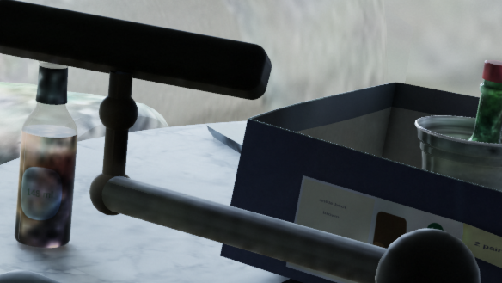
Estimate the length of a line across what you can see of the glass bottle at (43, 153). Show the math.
Actual size ≈ 4.6 cm
Edge pixels: (19, 152), (76, 156)
Size in pixels = √((76 − 19)² + (156 − 152)²) = 57 px
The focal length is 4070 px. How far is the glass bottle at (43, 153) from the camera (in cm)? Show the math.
Depth = focal length × actual size / size in pixels = 4070 × 4.6 / 57 = 328.5 cm
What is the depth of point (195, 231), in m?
2.355
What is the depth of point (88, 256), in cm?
330.4
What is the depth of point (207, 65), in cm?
242.9
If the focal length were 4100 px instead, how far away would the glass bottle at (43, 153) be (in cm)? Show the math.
Depth = focal length × actual size / size in pixels = 4100 × 4.6 / 57 = 330.9 cm
